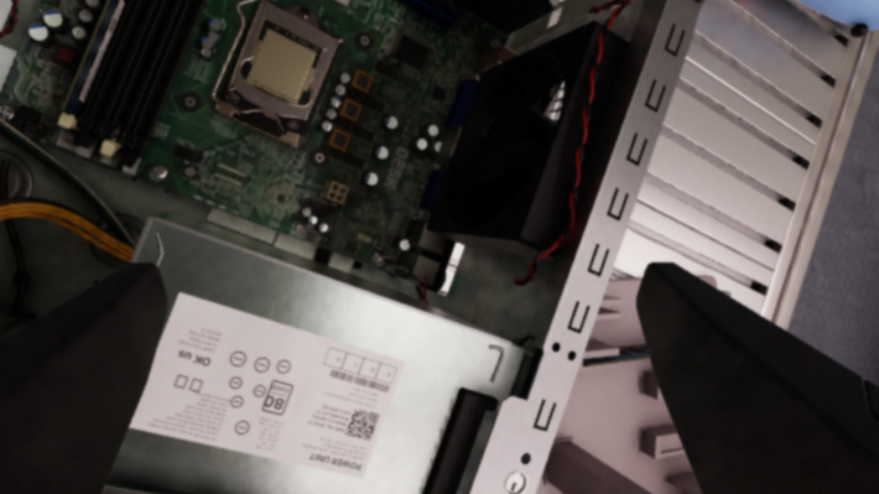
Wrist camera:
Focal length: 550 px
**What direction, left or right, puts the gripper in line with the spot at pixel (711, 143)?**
right

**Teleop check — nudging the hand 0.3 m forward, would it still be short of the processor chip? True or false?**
false

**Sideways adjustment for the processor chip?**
0.066 m left

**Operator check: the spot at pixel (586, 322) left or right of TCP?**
right

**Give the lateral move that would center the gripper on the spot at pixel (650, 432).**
0.193 m right

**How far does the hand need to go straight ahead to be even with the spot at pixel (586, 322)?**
0.070 m

